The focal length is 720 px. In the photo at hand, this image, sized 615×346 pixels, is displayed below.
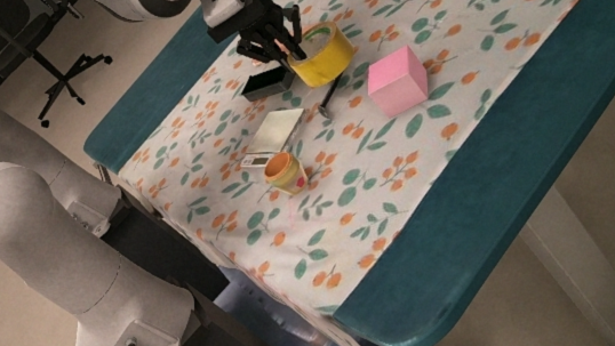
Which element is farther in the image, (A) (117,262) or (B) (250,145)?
(B) (250,145)

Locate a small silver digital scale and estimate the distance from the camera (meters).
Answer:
(272, 133), 1.288 meters

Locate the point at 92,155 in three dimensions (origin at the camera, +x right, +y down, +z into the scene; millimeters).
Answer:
(-549, -44, 1837)

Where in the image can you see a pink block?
(400, 69)

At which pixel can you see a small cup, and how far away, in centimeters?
(292,175), 111.9 centimeters

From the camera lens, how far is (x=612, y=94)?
897 mm

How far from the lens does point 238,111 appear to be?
1.467m

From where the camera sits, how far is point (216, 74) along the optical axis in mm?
1655

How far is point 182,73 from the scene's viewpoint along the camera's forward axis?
1.797m

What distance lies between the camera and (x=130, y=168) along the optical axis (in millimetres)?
1628

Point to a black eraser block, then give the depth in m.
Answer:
[266, 80], 1.409 m

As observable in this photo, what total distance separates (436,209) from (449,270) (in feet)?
0.338

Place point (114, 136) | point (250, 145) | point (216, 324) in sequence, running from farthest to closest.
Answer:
point (114, 136), point (250, 145), point (216, 324)

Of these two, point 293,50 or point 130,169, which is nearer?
point 293,50

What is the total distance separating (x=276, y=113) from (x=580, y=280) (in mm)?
599

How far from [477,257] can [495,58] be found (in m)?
0.344

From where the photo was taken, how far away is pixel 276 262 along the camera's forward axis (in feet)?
3.526

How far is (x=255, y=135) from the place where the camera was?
1.322m

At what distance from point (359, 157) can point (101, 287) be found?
1.389 feet

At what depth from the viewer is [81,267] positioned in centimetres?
98.6

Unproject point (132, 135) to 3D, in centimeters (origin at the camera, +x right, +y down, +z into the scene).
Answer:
(-42.6, -9.2, 175.1)
